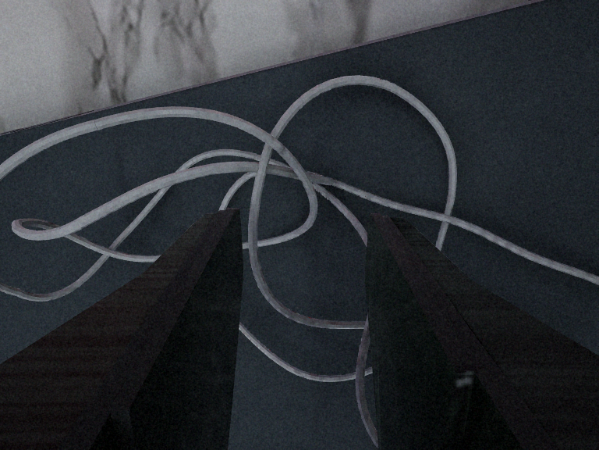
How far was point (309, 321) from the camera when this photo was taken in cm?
12.6

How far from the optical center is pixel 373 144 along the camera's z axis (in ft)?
0.457

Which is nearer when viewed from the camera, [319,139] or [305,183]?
[305,183]

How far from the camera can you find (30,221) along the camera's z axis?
0.433ft

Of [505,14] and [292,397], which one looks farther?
[292,397]

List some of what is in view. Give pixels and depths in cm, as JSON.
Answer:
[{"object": "thin white cable", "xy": [161, 183], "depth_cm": 9.9}]

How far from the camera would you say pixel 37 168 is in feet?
0.597

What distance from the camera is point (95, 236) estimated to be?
7.39 inches

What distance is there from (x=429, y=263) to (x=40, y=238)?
90 mm

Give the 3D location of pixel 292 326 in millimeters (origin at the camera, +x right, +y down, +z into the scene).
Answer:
(-3, 39, 178)

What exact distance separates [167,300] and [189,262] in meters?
0.011

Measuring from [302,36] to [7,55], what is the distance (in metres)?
0.145

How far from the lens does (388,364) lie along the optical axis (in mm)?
74

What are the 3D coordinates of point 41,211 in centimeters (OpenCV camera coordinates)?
(-10.7, -0.6, 19.1)

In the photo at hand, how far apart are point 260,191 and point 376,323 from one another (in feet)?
0.140

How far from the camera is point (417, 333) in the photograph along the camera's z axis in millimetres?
58

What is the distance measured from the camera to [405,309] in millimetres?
64

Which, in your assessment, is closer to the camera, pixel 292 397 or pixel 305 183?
pixel 305 183
